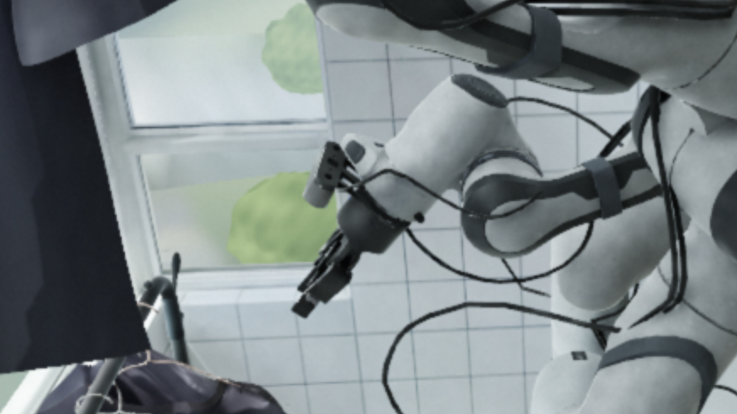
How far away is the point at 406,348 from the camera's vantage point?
119.18 inches

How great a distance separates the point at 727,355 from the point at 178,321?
3.509 ft

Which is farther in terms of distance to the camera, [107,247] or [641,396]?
[641,396]

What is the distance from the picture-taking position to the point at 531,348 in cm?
298.9

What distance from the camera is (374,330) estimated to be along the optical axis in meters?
3.012

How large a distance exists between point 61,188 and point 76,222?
26 mm

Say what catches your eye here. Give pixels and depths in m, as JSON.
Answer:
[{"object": "garment rack", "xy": [103, 381], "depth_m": 1.536}]

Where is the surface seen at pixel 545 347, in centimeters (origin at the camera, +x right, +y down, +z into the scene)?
(48.4, 38.5, 298.3)

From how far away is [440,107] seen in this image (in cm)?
123.9

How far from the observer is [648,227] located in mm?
1379

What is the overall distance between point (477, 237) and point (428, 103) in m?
0.163

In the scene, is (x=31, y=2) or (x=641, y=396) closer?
(x=31, y=2)

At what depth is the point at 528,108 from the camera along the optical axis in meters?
2.705

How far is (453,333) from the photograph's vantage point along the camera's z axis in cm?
299.3

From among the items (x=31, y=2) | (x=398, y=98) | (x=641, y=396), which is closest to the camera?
(x=31, y=2)

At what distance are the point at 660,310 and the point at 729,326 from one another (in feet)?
0.207

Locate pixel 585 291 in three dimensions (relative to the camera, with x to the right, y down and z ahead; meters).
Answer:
(0.272, 0.106, 1.360)

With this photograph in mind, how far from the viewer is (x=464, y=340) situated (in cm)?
299.9
